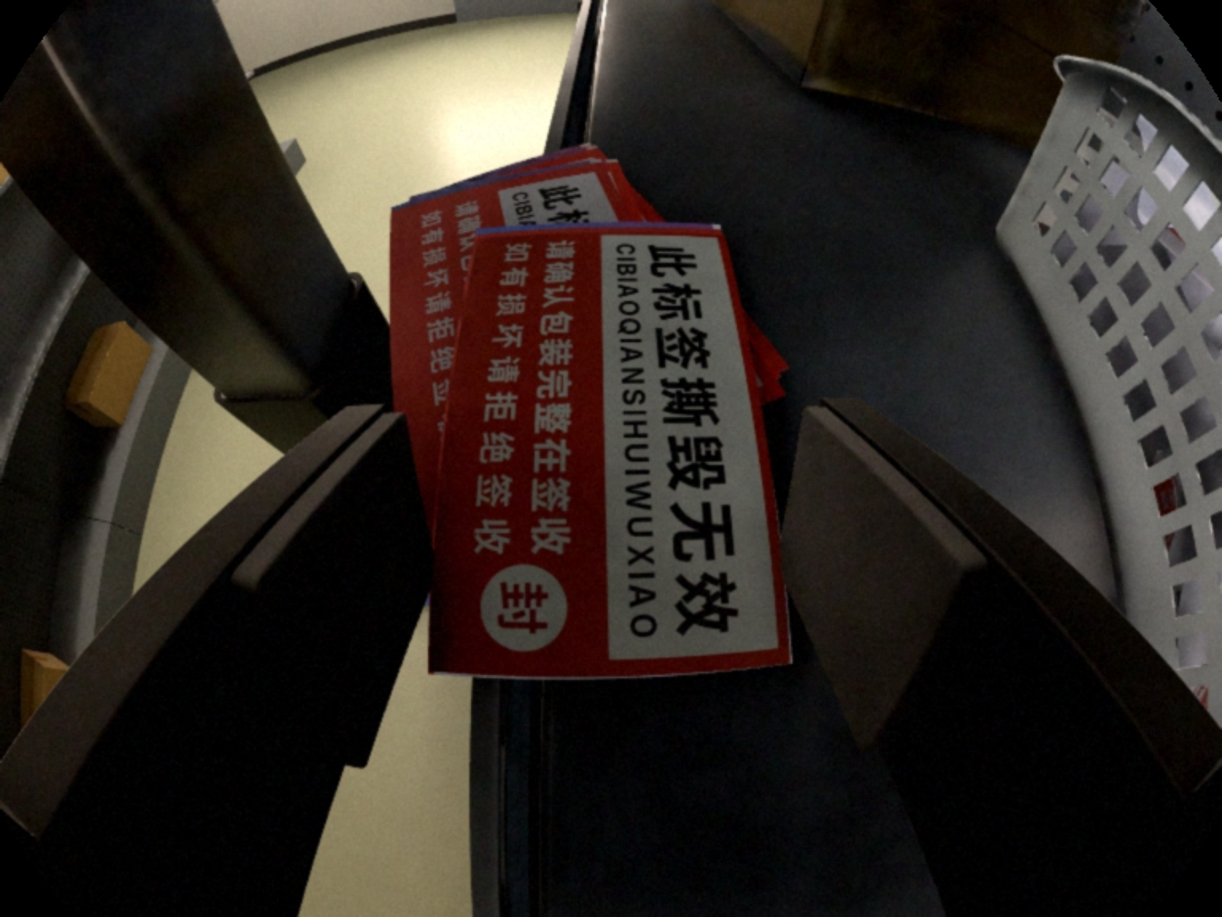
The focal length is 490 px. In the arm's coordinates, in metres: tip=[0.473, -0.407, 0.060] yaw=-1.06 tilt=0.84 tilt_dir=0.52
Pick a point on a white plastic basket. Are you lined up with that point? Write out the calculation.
White plastic basket: at (1085, 360)
Spot straight below the gripper: (606, 509)
Gap right in the picture ≈ 0.128 m
Gap up in the picture ≈ 0.032 m
Picture right, in the arm's axes = (cos(yaw), sin(yaw)) = (cos(-1.06), sin(-1.06)) = (0.489, -0.872)
Picture up, in the arm's axes = (-sin(yaw), cos(yaw)) = (0.872, 0.489)
Move = gap right * picture right + gap up * picture up = 0.128 * (0.489, -0.872) + 0.032 * (0.872, 0.489) = (0.090, -0.096) m
Target = tip + move = (0.473, -0.407) + (0.090, -0.096) = (0.563, -0.503) m
Distance to move = sqrt(0.090^2 + (-0.096)^2) = 0.132 m
Lined up (within 0.02 m)? 0.132 >= 0.02, so no
